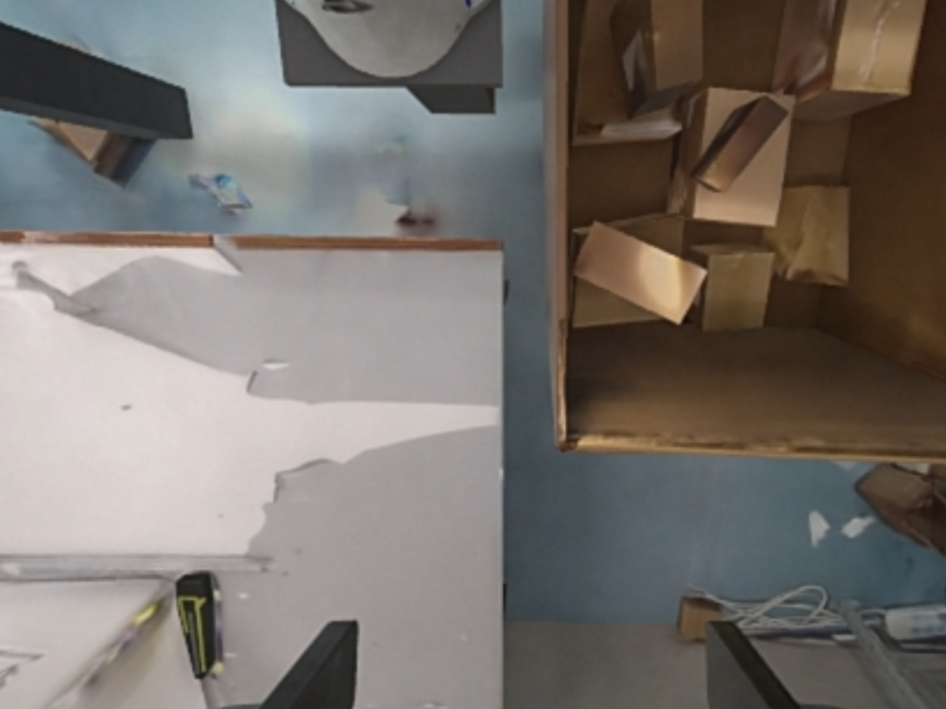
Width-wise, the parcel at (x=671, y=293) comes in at 8 centimeters.
